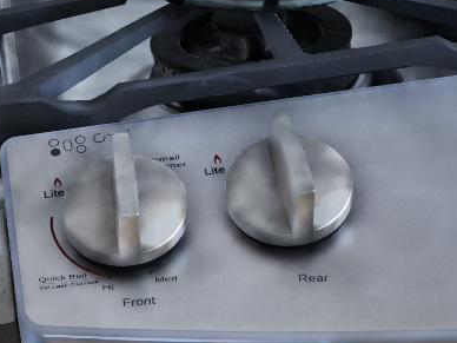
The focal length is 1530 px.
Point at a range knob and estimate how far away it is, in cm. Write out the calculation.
Position in the image: (113, 223)
Opposite edges: (77, 174), (173, 251)
Span in pixels = sqrt((173 - 77)^2 + (251 - 174)^2) = 123 px
Real span: about 5.3 cm
Distance from the camera = focal length * real span / span in pixels = 1530 * 5.3 / 123 = 65.9 cm
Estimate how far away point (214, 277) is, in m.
0.622
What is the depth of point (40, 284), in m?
0.626
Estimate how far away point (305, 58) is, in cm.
70.6
